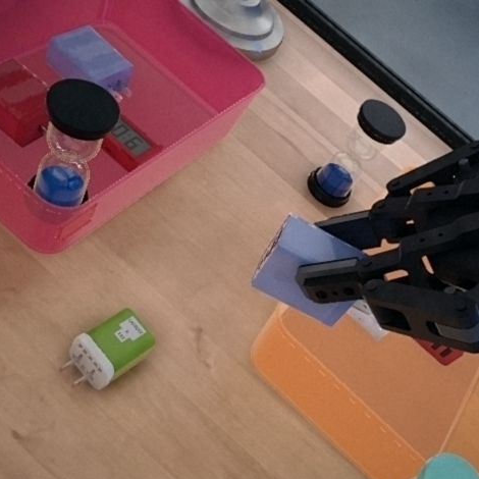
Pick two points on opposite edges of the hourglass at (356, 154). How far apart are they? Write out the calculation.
True size ≈ 11.0 cm
Opposite edges: (320, 202), (392, 107)
Size in the image = √((392 - 320)² + (202 - 107)²) = 119 px
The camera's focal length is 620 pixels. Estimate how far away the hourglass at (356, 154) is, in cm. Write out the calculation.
Depth = focal length × true size / size in the image = 620 × 11.0 / 119 = 57.3 cm
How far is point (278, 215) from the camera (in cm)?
56.3
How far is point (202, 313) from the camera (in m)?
0.47
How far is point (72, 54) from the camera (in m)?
0.52
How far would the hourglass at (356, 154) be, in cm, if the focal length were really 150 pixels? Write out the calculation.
Depth = focal length × true size / size in the image = 150 × 11.0 / 119 = 13.9 cm
